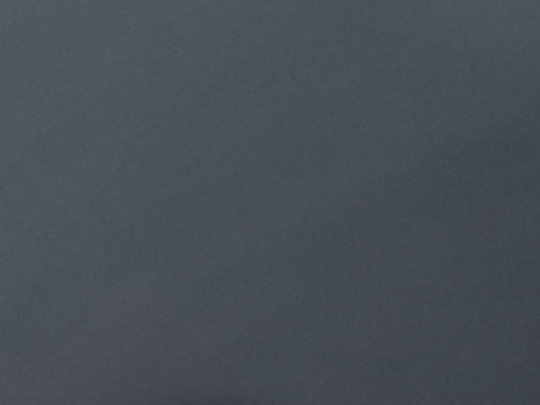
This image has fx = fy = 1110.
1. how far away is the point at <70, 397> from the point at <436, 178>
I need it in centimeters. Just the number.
3.5
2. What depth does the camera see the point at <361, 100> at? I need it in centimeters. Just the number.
9.2
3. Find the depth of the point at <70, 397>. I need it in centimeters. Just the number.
8.9
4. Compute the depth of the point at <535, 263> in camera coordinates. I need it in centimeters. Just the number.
9.4
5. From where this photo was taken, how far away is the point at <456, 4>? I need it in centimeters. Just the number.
9.3
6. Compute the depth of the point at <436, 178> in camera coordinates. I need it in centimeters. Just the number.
9.3
